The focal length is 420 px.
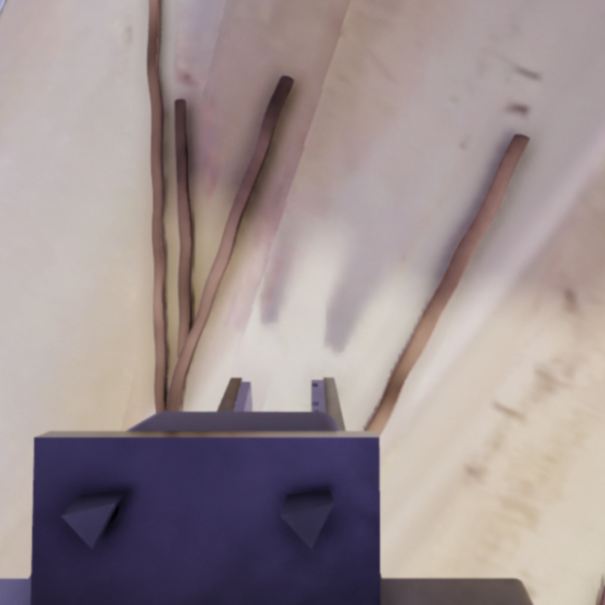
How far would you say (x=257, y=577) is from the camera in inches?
1.25

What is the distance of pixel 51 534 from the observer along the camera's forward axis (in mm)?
32

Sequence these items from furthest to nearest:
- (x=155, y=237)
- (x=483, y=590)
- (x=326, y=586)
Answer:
1. (x=155, y=237)
2. (x=483, y=590)
3. (x=326, y=586)

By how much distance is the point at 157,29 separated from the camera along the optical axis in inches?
7.05

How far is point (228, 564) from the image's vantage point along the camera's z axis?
3.2 cm

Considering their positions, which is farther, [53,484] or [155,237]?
[155,237]

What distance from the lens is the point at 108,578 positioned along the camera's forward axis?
3.2cm

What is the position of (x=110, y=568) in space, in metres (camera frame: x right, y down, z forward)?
(-0.015, 0.021, 0.032)

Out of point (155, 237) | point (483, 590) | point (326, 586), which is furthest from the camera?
point (155, 237)

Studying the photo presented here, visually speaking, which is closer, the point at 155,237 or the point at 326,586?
the point at 326,586

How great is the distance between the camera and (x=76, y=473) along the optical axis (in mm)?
32

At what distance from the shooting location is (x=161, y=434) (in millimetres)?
33

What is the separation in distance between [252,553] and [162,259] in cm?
15.9

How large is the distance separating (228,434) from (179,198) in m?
0.157

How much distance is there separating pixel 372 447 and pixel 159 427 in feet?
0.073

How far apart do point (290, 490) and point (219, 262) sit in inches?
5.49

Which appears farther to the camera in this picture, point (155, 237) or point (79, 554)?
point (155, 237)

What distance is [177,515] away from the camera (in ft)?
0.105

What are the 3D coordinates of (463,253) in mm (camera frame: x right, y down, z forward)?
(53, -16, 137)

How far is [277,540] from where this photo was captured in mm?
32

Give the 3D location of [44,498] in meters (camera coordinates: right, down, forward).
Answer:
(-0.020, 0.015, 0.032)
